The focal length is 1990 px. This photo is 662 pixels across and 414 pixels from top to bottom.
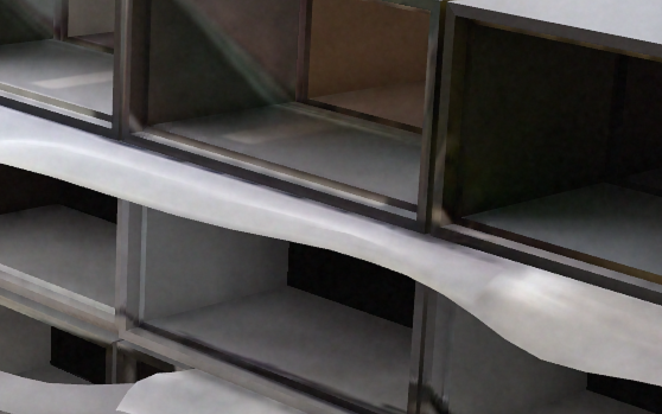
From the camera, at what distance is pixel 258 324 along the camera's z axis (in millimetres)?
1099

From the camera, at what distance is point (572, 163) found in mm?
973

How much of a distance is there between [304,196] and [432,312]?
0.09 metres

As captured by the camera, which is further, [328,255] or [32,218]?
[32,218]

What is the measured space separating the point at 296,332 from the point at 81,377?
11.36 inches

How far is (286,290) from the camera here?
1.16m

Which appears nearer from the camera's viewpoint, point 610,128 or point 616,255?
point 616,255

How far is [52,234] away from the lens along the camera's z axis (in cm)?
124.6

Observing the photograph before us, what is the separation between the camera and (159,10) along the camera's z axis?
3.445 feet

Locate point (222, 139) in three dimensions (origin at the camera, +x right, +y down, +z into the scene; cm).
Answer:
(-5.7, -3.5, 104.1)

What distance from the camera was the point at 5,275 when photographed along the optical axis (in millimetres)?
1172

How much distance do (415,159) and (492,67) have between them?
0.398 ft

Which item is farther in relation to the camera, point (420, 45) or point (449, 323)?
point (420, 45)

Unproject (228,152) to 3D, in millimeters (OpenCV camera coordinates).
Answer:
(-53, -28, 1021)

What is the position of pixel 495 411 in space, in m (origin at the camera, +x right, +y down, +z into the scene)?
(0.080, 0.099, 0.971)

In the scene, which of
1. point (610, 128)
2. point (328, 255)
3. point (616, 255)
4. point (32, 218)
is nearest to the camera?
point (616, 255)

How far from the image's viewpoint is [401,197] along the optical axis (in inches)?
37.27

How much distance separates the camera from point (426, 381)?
93.7 centimetres

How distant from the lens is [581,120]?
97.1 cm

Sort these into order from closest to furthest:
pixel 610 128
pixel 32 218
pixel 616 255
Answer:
pixel 616 255, pixel 610 128, pixel 32 218

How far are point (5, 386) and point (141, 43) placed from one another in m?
0.20

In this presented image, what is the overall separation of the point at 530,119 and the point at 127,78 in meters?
0.23

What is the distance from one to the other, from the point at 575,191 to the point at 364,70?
0.24 meters
